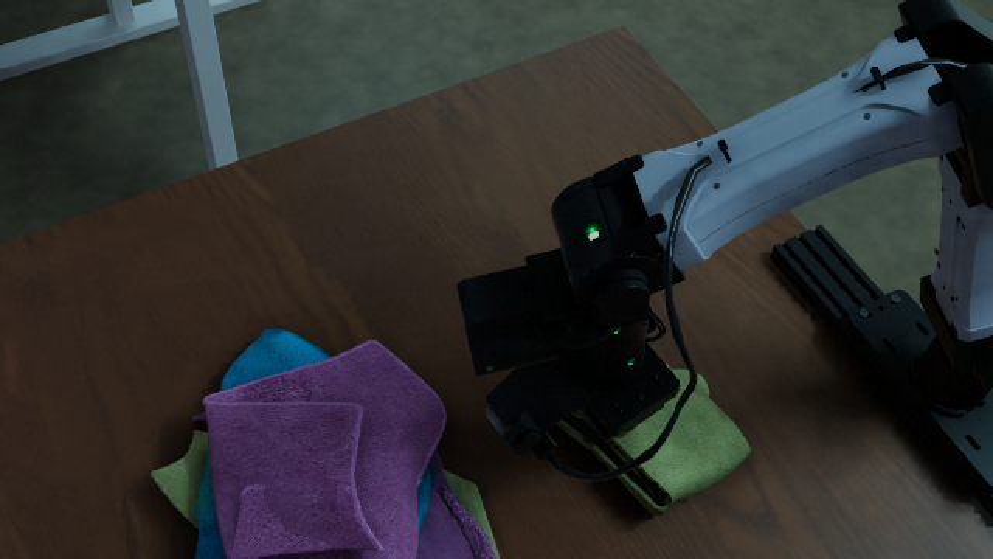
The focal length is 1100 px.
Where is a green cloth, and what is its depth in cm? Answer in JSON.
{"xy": [180, 493], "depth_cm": 87.2}
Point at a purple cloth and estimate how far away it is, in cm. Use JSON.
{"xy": [317, 452], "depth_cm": 84.2}
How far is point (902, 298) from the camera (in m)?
1.029
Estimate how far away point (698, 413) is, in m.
0.946
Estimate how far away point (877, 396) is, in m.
1.009
